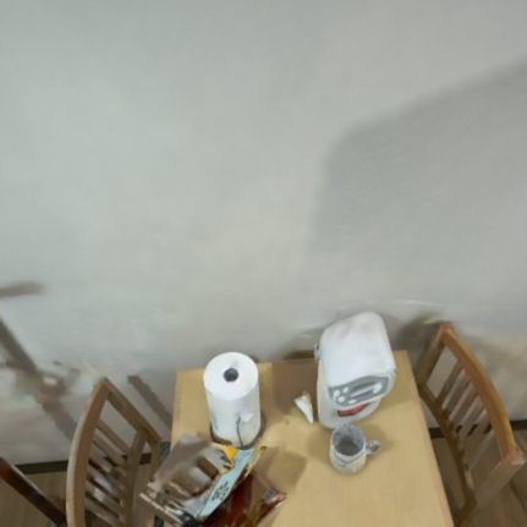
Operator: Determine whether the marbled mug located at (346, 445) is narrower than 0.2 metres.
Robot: yep
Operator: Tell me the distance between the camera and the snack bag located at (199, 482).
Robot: roughly 1.35 metres
